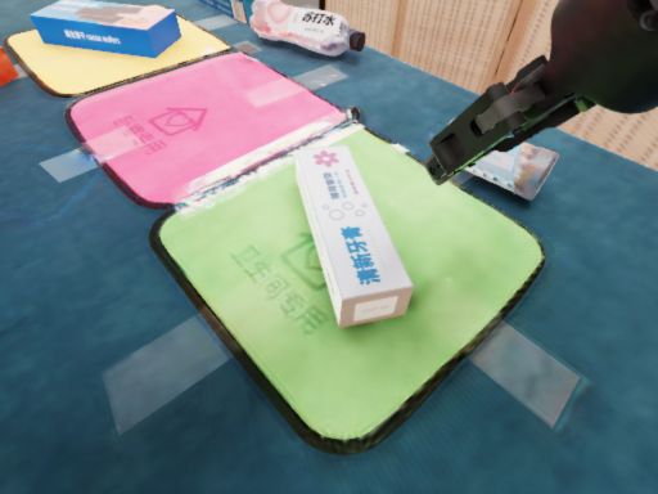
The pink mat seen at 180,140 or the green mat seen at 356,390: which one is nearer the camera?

The green mat, by the look of it.

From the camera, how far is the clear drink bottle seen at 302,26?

I'd estimate 62.2 centimetres.

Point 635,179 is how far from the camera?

About 44.8 centimetres.

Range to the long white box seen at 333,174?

Looks like 36.9 centimetres.

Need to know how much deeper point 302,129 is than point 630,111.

That's about 31.0 centimetres.

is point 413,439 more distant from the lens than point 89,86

Nope

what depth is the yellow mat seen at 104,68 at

The depth is 59.3 centimetres.

